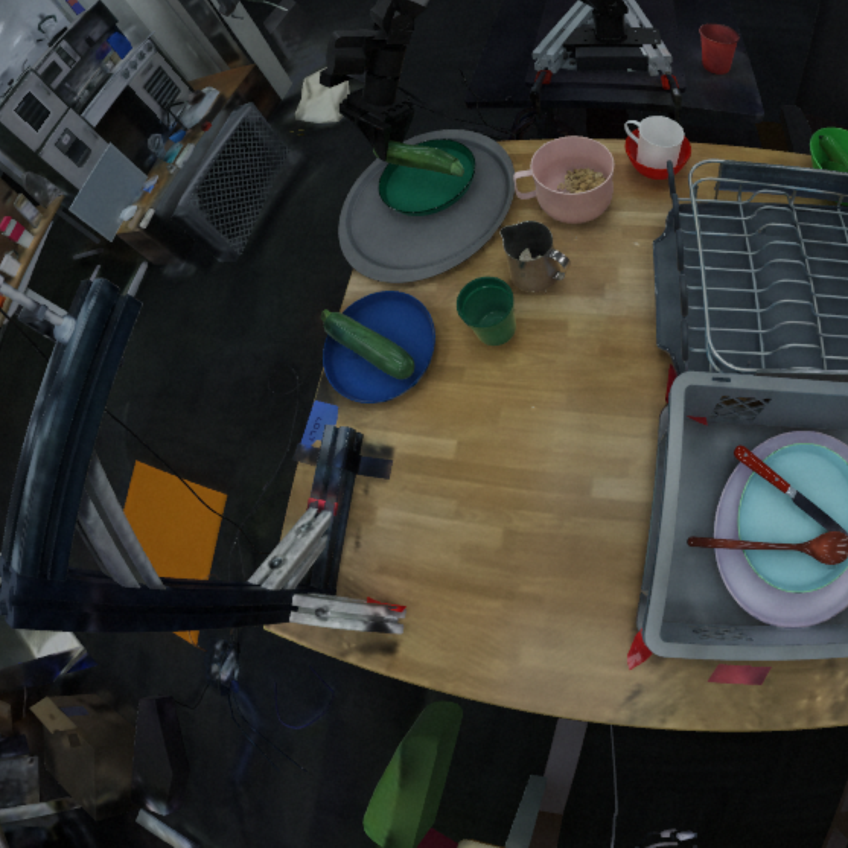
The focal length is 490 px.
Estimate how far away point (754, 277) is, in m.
0.56
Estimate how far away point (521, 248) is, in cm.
70.9
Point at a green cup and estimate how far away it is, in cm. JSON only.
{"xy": [474, 303], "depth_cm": 67.4}
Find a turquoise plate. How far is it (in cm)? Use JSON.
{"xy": [833, 487], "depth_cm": 47.1}
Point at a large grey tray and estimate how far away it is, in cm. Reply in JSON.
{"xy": [489, 198], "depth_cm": 79.2}
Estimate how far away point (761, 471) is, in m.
0.49
